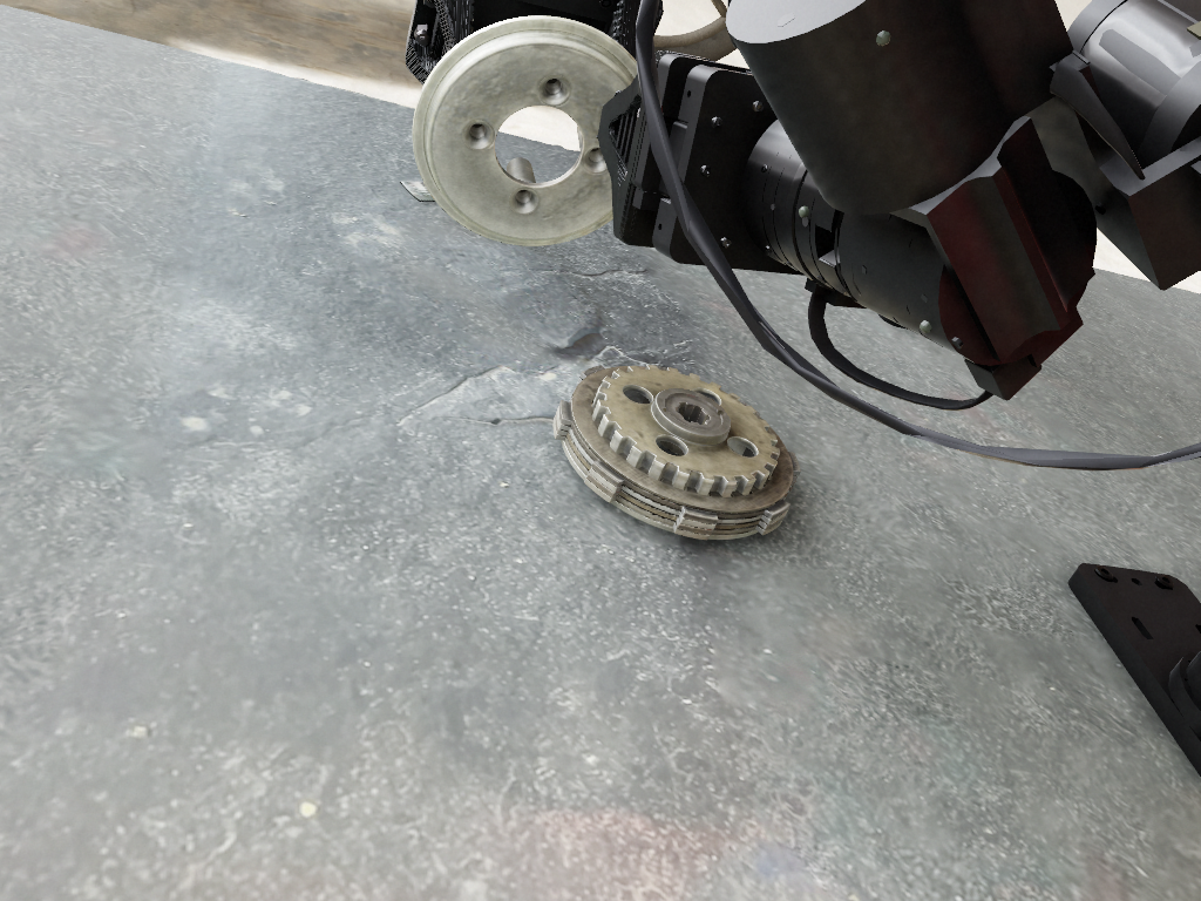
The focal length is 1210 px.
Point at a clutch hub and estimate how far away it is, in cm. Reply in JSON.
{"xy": [735, 440], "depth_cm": 56.6}
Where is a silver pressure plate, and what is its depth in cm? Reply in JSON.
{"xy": [462, 101], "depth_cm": 51.7}
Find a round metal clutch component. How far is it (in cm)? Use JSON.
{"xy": [753, 500], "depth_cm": 54.1}
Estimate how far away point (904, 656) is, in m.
0.515
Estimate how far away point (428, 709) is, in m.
0.408
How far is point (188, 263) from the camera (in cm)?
58.3
